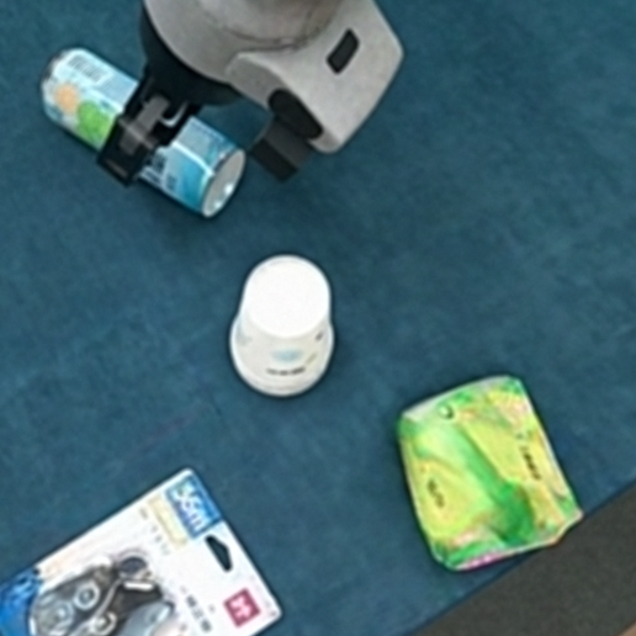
Depth check: which is nearer the camera, the spot at pixel (174, 387) or the spot at pixel (160, 613)?
Answer:
The spot at pixel (160, 613).
I want to know how far the spot at pixel (20, 383) is from the camera. Use millimetres.
Answer:
Roughly 538 mm.
How far away does the spot at pixel (549, 346) sit from the point where this was shot? Use millimetres.
Answer:
Roughly 582 mm.
Guess how far the spot at pixel (290, 530) is from the lens. Use millimetres.
Answer:
Roughly 518 mm.
Camera-to-spot at pixel (369, 265) range? Use millimetres.
Answer:
Roughly 593 mm.
